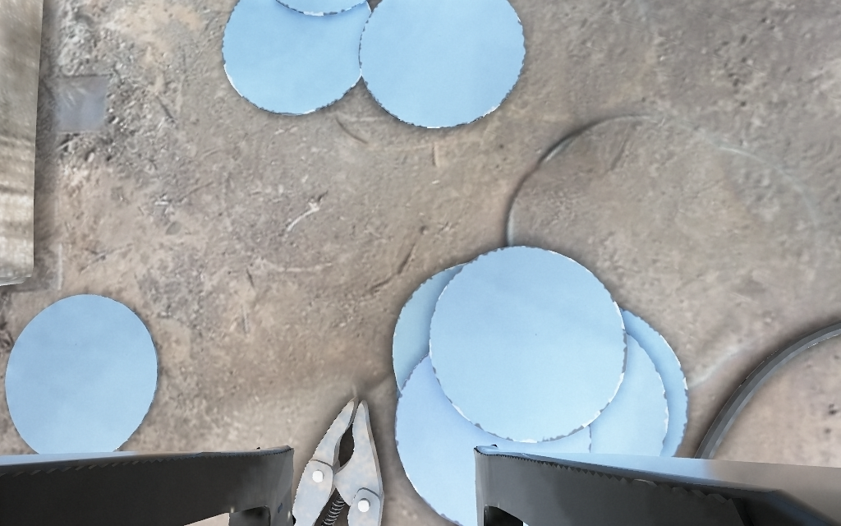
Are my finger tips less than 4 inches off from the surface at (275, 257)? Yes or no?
no
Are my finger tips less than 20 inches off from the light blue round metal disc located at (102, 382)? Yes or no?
yes
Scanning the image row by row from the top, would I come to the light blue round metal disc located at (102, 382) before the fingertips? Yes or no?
yes
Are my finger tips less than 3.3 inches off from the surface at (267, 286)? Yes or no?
no
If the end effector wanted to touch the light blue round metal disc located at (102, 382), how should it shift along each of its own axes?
8.5 inches left; 0.8 inches down; 7.2 inches forward
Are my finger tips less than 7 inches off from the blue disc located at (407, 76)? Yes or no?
no
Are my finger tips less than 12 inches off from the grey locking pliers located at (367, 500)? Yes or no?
yes
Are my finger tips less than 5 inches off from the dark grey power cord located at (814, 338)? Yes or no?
no
